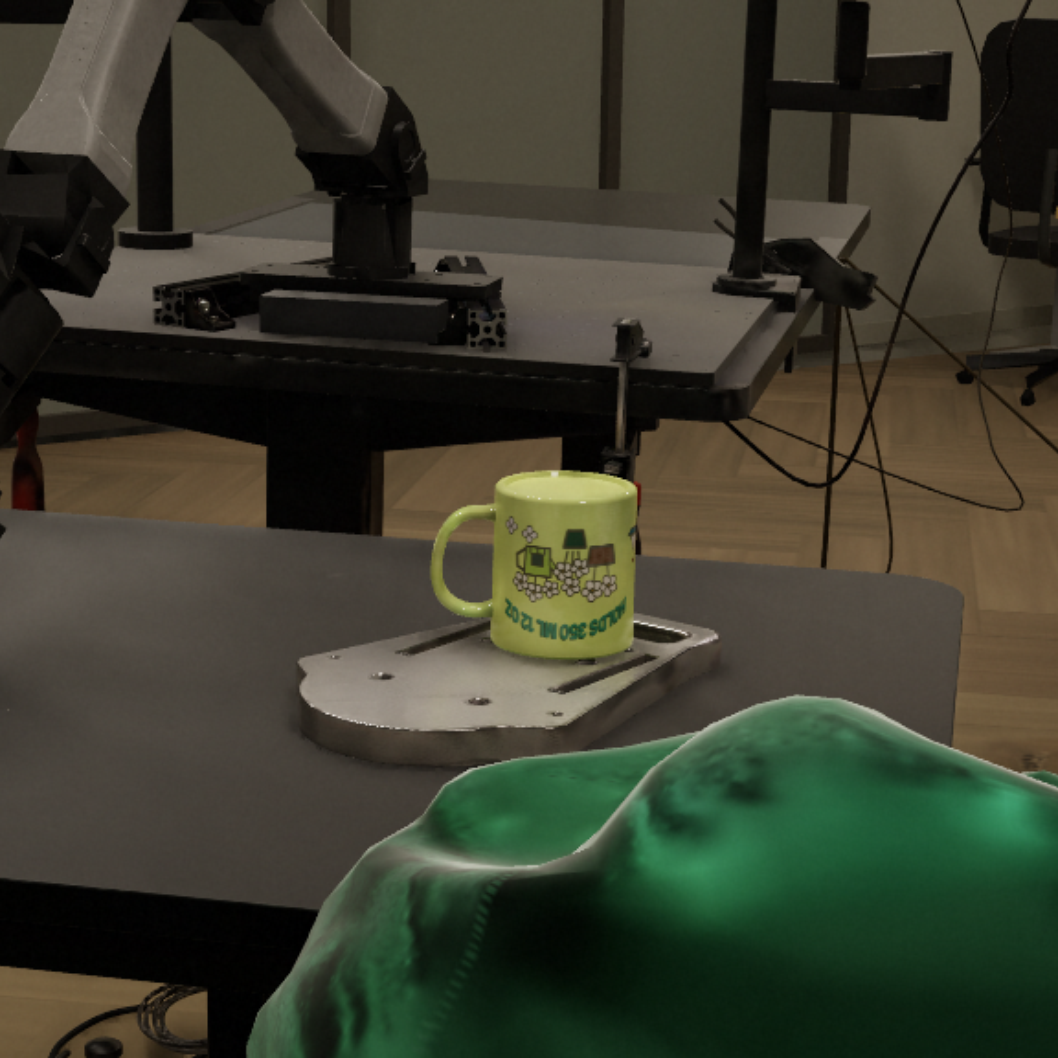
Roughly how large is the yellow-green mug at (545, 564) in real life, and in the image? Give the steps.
True span ≈ 12.1 cm
Edge pixels: (431, 561), (635, 567)
Span in pixels = √((635 − 431)² + (567 − 561)²) = 204 px
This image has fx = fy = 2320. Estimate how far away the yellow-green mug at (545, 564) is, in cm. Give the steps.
Depth = focal length × true span / span in pixels = 2320 × 12.1 / 204 = 137.6 cm
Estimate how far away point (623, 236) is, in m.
2.613
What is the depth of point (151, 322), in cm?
183.0
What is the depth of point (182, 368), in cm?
178.0
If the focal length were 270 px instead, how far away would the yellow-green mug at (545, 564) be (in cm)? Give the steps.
Depth = focal length × true span / span in pixels = 270 × 12.1 / 204 = 16.0 cm
